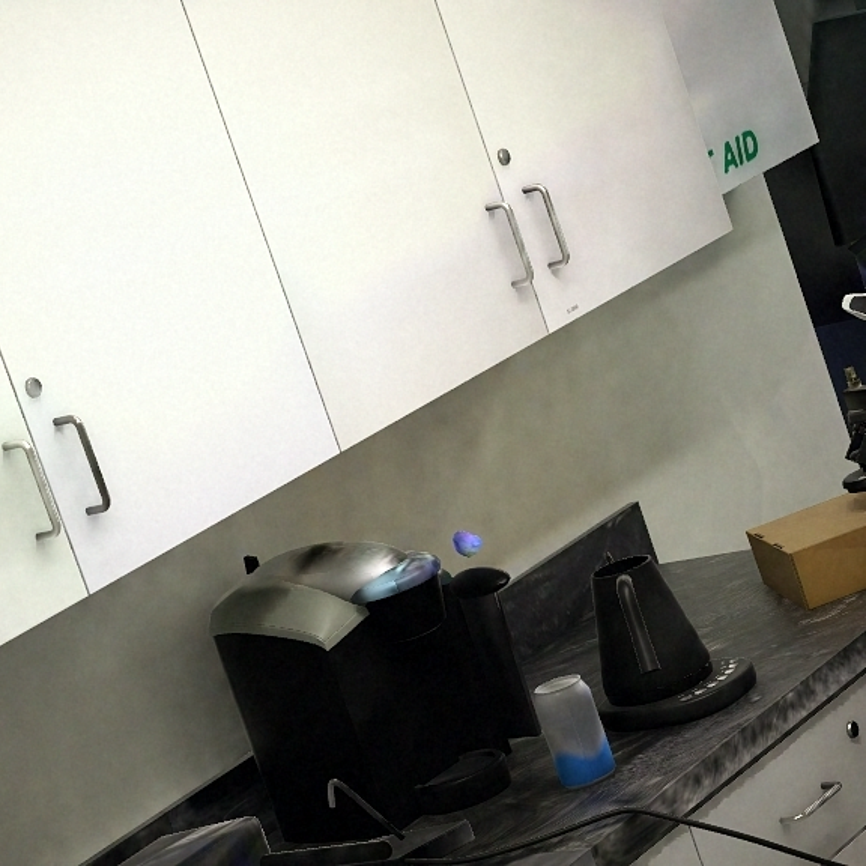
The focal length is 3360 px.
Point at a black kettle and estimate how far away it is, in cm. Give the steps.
Position in the image: (654, 650)
Edge pixels: (643, 555), (660, 700)
Span in pixels = sqrt((660 - 643)^2 + (700 - 555)^2) = 146 px
Actual span ≈ 18.3 cm
Depth = focal length * actual span / span in pixels = 3360 * 18.3 / 146 = 421.2 cm
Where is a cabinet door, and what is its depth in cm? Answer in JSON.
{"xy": [99, 230], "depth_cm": 366.9}
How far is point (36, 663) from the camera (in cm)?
394.4
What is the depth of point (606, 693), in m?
4.09
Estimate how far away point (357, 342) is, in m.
3.96
